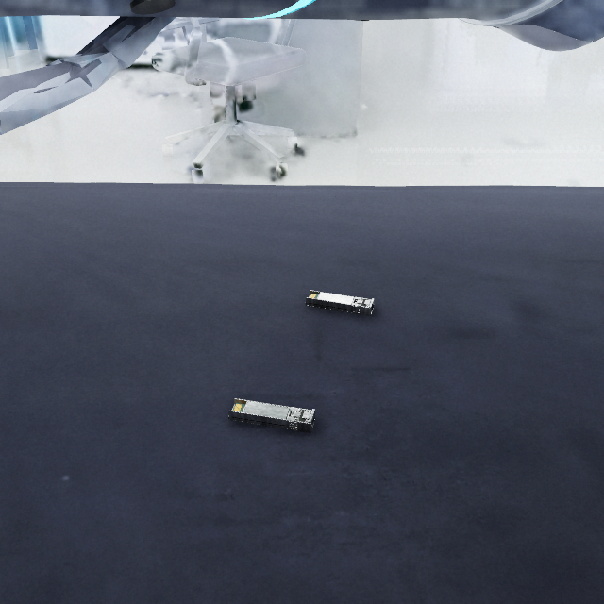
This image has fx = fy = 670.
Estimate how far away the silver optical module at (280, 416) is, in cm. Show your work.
Actual span ≈ 5.7 cm
Opposite edges: (231, 410), (315, 421)
Span in the image = √((315 − 231)² + (421 − 410)²) = 85 px
Distance from the camera = focal length × actual span / span in the image = 670 × 5.7 / 85 = 44.9 cm
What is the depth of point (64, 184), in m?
0.79
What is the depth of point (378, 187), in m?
0.80
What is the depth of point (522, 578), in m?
0.35
